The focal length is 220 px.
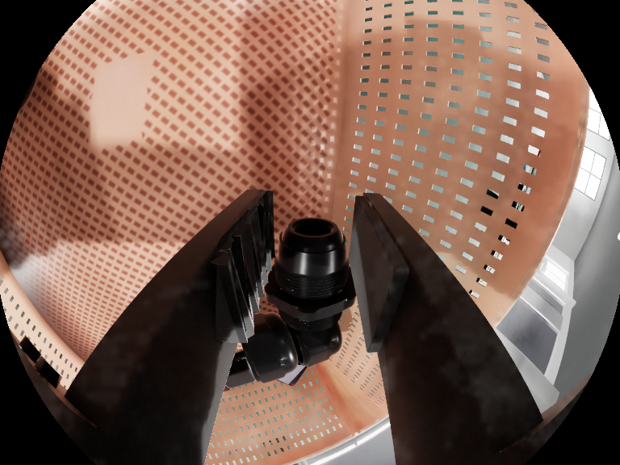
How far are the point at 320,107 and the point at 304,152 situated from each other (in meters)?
0.021

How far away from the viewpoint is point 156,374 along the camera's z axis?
18 millimetres

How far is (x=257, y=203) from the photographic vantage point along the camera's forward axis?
6.3 centimetres

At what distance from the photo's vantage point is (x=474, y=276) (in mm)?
60

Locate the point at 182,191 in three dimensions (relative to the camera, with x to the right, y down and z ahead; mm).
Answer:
(-49, -16, 73)

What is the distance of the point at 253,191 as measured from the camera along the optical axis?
74mm

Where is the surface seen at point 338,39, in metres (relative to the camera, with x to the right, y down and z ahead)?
(0.012, -0.082, 0.066)

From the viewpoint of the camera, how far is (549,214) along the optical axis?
0.114 feet

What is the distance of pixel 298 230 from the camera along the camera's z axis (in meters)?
0.093

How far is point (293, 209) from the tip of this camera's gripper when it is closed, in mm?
21

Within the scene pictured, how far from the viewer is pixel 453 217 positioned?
0.205 ft

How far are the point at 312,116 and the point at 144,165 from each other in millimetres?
68

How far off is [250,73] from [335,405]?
0.226m

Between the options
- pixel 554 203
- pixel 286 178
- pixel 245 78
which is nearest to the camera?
pixel 554 203

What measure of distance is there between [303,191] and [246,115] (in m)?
0.042

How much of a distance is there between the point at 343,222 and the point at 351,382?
0.137 metres

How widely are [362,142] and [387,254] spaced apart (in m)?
0.060

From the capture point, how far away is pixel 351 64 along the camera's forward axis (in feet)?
0.235

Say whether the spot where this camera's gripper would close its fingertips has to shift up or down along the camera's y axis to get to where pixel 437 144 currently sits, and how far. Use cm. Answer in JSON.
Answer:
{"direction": "up", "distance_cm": 2.7}

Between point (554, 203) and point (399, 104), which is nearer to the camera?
point (554, 203)

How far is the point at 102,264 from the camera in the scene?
0.066 metres

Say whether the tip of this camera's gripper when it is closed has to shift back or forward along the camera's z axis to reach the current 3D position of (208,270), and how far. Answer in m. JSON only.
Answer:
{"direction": "back", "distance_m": 0.046}

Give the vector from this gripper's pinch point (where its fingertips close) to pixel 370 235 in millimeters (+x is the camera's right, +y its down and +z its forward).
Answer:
(15, 3, -29)

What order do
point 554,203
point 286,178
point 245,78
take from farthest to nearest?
point 286,178
point 245,78
point 554,203

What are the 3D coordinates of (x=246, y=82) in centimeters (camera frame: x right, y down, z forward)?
(-2.3, -5.4, 6.3)

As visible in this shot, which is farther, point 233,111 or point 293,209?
point 293,209

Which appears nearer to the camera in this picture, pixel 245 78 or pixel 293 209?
pixel 245 78
